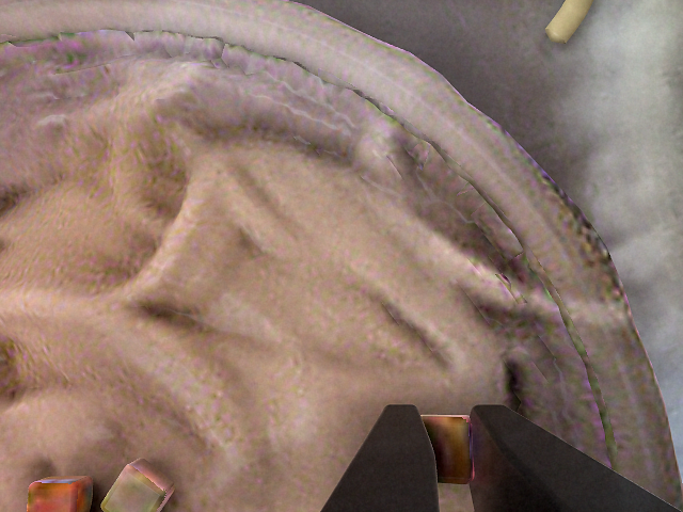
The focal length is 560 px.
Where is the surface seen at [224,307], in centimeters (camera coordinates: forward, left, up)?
(9.2, 1.9, -0.8)

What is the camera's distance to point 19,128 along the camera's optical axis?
0.105m

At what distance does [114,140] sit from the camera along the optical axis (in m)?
0.102

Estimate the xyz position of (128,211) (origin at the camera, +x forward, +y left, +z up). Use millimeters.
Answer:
(95, 36, 7)

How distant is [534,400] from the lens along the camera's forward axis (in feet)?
0.311

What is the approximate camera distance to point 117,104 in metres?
0.098

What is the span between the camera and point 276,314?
9.2 cm

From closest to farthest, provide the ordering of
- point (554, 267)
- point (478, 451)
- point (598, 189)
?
1. point (478, 451)
2. point (554, 267)
3. point (598, 189)

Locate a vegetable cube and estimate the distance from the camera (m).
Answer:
[139,488], 0.085 m

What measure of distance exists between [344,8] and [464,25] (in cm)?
3.5

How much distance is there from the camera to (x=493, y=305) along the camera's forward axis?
93mm

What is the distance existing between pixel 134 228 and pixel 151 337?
0.060 ft

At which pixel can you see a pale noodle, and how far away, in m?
(565,27), 0.155 m

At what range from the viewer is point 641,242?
15.4cm

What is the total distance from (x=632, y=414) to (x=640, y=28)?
0.394 feet

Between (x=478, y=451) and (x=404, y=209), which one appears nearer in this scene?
(x=478, y=451)

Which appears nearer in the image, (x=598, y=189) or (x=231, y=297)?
(x=231, y=297)

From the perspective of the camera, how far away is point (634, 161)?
0.156 metres

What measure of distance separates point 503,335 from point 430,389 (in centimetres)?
1.5
